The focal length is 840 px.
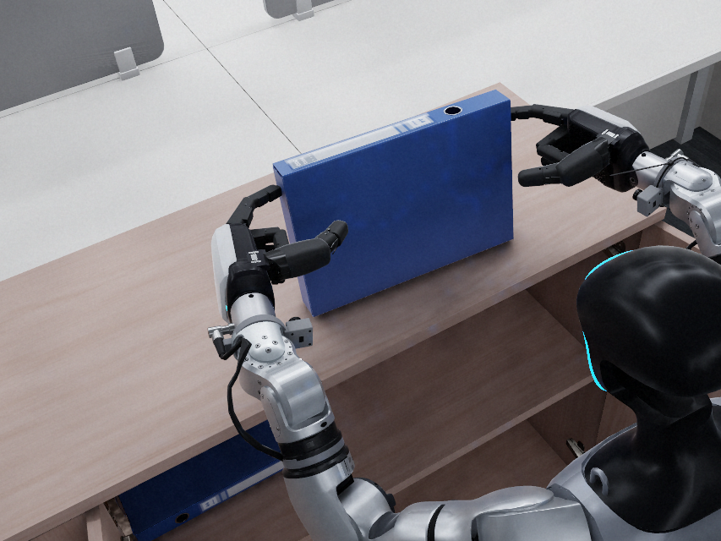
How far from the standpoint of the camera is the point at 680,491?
0.662m

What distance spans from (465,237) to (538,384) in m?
0.482

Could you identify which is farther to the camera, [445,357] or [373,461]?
[445,357]

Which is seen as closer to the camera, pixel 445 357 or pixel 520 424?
pixel 445 357

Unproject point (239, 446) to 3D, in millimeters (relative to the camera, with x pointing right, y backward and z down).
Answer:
(-206, -1451, 301)

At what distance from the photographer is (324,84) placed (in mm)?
1798

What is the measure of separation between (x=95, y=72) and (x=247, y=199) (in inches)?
39.07

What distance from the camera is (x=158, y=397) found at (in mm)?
1069

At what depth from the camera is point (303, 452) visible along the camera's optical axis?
0.793 meters

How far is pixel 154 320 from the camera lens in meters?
1.162

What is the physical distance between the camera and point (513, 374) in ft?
5.118

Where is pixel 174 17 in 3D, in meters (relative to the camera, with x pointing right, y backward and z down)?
(-0.447, -2.049, -0.609)

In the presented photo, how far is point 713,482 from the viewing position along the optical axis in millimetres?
666

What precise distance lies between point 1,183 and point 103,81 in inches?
14.16

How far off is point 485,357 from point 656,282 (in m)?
1.007

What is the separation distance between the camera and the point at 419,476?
1.440 m

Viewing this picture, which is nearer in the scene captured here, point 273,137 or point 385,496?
point 385,496
